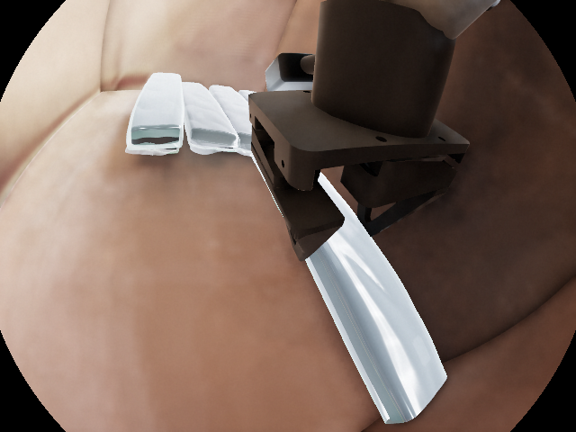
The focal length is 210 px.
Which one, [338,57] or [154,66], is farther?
[154,66]

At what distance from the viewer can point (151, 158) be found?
0.597 feet

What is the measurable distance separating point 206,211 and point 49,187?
0.166 m

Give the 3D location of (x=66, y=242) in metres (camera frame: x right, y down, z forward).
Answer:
(-0.155, 0.019, 0.090)

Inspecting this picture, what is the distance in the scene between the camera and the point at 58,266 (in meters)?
0.077

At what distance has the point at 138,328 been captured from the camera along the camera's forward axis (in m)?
0.083

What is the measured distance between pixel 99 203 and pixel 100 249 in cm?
4.6

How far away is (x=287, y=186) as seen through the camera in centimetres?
8.4

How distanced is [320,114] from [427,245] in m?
0.130

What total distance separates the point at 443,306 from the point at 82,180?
0.320m

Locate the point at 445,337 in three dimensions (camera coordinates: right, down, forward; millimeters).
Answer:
(121, 92, 113)

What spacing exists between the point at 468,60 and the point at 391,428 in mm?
242

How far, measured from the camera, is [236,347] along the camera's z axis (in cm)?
9.9

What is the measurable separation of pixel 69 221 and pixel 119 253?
5.9 centimetres

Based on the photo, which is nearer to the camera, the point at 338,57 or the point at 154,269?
the point at 338,57

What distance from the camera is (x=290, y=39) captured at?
0.314 meters

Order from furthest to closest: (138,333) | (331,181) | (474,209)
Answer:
1. (331,181)
2. (474,209)
3. (138,333)

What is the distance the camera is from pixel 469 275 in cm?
10.5

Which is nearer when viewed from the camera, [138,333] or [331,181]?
[138,333]

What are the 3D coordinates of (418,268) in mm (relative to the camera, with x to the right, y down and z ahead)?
(103, 42, 143)

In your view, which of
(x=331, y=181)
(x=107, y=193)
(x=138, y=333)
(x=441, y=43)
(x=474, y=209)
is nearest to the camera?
(x=441, y=43)

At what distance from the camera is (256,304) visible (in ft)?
0.401

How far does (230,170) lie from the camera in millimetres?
211
